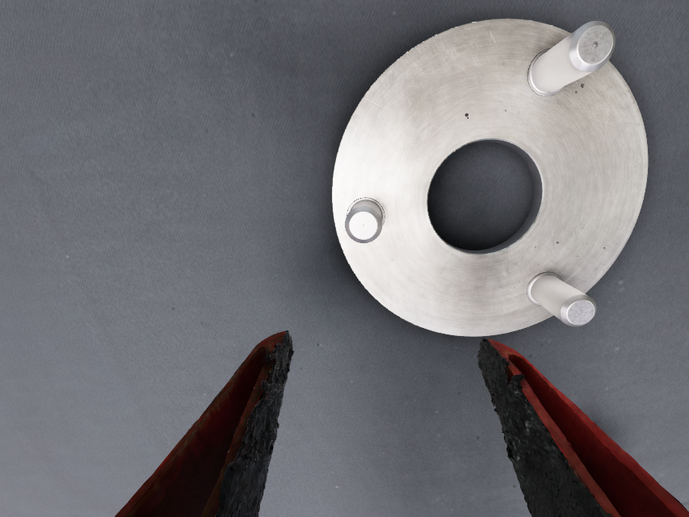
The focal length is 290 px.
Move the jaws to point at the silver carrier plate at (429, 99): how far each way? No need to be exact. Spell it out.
right two centimetres, then up eight centimetres

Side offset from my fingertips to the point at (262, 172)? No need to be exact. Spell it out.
left six centimetres

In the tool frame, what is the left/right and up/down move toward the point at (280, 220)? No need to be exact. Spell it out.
left five centimetres, then up three centimetres

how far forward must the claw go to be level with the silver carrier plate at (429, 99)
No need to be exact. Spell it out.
six centimetres

